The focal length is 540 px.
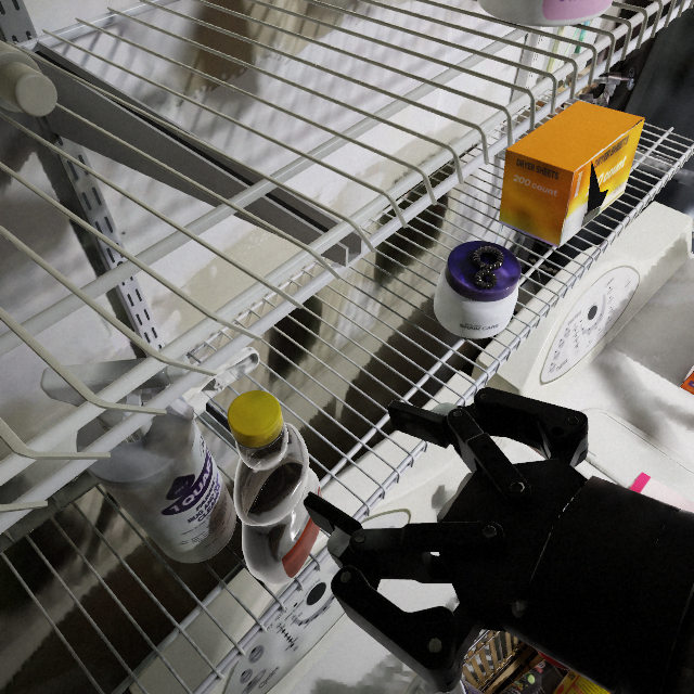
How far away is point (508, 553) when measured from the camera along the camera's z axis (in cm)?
22.5

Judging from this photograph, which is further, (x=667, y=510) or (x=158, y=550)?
(x=158, y=550)

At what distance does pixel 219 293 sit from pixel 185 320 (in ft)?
0.187

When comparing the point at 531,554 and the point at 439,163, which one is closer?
the point at 531,554

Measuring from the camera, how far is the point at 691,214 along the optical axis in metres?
1.344

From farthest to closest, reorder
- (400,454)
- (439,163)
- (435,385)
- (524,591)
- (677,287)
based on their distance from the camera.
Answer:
(435,385) > (677,287) > (400,454) > (439,163) > (524,591)

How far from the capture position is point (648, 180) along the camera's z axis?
4.463 feet

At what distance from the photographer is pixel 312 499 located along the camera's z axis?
0.276m

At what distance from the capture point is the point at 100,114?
0.344 meters

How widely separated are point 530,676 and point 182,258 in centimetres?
68.4

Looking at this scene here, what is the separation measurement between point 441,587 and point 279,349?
0.448 meters

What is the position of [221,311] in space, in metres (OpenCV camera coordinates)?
(-0.049, -0.014, 0.211)

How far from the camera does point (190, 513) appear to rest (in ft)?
1.433

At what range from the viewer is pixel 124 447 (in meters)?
0.373

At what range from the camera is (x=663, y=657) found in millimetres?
171

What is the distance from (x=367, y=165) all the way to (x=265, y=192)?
23.18 inches

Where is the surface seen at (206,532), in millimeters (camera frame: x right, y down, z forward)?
(-124, 165, 481)

